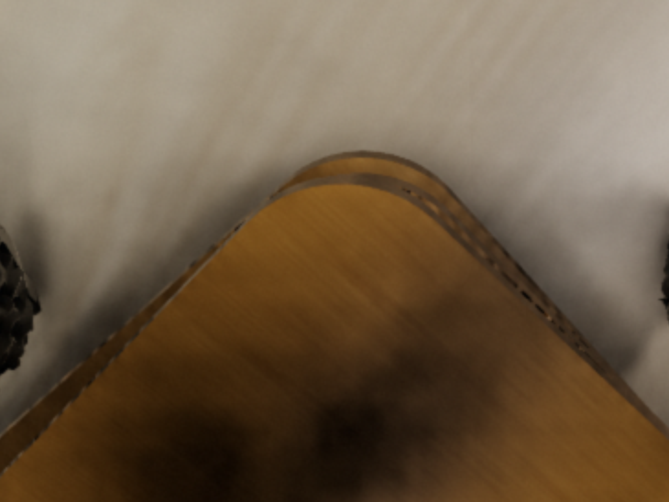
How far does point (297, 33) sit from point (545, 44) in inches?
1.24

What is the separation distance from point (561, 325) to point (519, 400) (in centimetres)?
1.1

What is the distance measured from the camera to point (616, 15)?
84 millimetres

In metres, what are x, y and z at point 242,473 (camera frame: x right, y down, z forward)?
(-0.012, 0.029, 0.098)

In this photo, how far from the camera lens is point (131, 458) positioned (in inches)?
3.86

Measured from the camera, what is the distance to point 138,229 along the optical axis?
100 mm

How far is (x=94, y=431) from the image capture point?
0.097 m

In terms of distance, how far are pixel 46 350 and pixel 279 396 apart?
39mm

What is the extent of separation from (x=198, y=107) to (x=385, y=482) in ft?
0.182

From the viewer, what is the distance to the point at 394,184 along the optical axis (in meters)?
0.086

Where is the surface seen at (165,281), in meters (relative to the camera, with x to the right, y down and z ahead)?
(-0.024, 0.004, 0.103)

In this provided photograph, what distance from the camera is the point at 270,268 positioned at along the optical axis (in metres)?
0.086

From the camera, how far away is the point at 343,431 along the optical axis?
0.308 feet

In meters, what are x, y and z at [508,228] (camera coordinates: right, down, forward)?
(0.024, -0.003, 0.095)

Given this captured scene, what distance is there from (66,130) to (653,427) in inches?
3.38

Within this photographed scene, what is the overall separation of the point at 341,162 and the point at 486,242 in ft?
0.072

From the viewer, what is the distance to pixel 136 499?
3.95 inches

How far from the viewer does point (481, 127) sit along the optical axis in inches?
3.56
